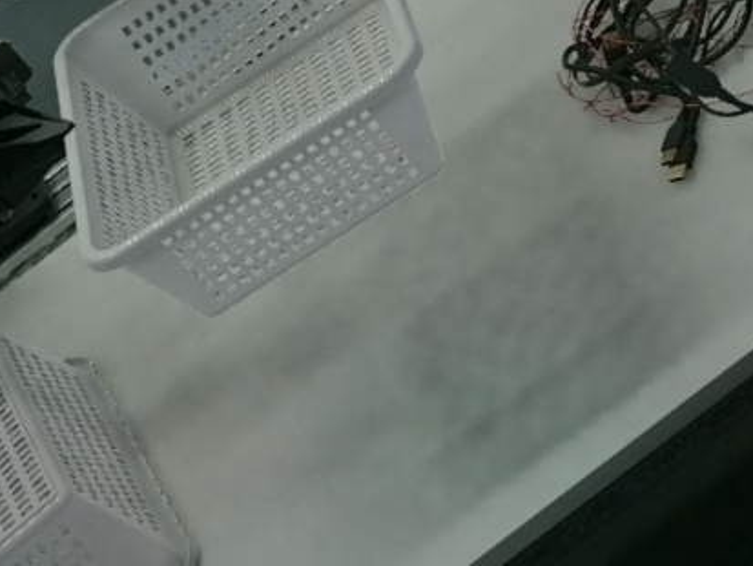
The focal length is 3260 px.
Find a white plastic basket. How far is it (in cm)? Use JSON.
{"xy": [115, 57], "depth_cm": 248.4}
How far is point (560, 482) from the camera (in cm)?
219.4
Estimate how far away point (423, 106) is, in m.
2.195
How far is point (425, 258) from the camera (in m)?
2.476
